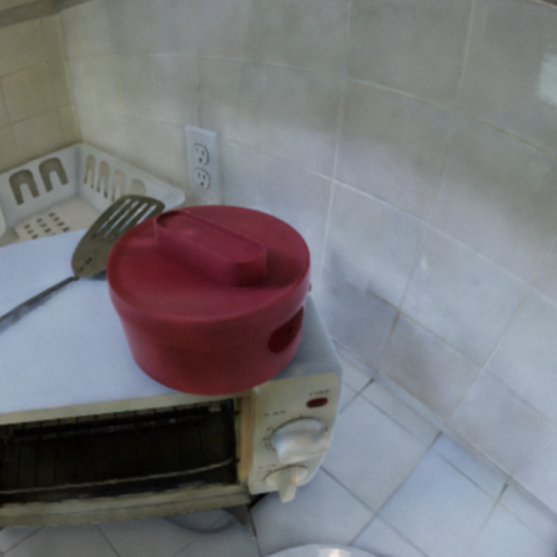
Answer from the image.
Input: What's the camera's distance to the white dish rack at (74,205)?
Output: Roughly 78.2 centimeters
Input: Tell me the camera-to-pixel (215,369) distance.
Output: Roughly 20.4 centimeters
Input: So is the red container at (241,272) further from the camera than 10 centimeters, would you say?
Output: Yes
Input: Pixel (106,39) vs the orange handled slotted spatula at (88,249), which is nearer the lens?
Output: The orange handled slotted spatula at (88,249)
